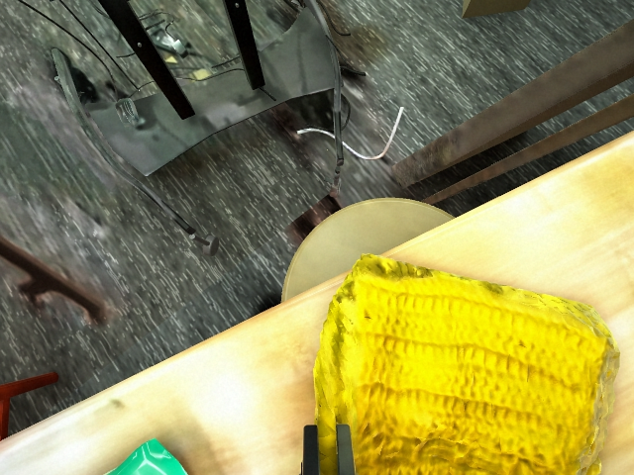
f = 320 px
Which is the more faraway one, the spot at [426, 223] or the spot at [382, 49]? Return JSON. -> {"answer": "spot at [382, 49]"}
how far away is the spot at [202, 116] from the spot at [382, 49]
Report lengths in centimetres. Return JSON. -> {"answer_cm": 86}
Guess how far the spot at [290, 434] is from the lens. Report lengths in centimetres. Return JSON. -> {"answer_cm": 20}
